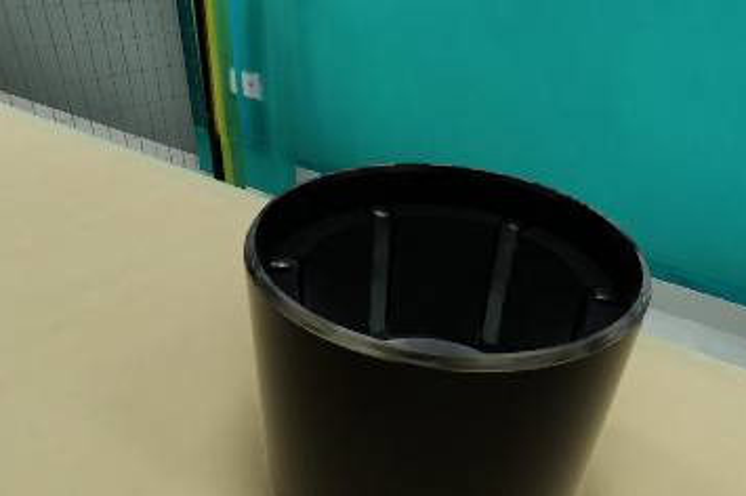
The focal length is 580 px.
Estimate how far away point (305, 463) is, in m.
0.096
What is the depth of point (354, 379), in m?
0.079
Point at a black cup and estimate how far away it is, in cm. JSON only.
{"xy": [459, 303], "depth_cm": 14.4}
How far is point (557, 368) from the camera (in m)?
0.078
